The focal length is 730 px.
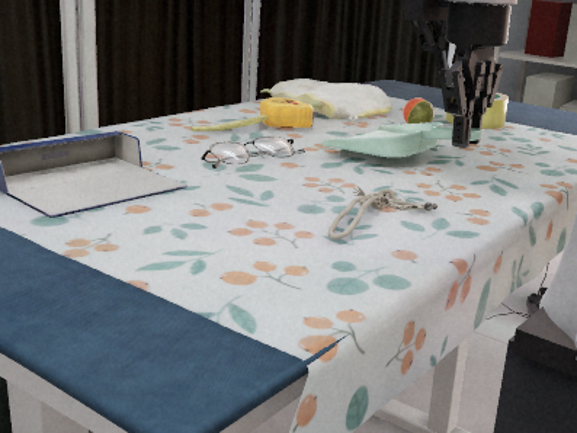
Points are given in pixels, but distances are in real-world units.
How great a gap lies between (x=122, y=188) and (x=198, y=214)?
107 mm

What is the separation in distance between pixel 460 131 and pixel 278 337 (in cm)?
47.4

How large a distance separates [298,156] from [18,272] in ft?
1.472

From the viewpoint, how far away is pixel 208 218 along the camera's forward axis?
73.8cm

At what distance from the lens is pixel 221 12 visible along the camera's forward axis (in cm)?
156.7

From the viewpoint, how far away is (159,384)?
0.463m

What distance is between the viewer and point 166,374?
0.474m

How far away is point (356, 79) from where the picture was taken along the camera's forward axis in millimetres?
1814

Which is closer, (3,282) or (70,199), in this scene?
(3,282)

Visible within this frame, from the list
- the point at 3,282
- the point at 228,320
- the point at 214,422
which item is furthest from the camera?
the point at 3,282

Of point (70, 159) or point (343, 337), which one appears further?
point (70, 159)

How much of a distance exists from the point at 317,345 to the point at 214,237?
21.3 centimetres

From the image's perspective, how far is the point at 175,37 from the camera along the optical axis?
147.3 cm

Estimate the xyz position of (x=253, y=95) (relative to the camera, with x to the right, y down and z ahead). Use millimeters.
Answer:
(-77, -277, 1701)

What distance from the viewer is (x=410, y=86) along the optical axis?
1539 mm

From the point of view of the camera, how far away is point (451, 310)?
2.161 ft

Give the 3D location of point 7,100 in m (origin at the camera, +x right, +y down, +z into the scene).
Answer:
(-0.420, -0.174, 1.163)
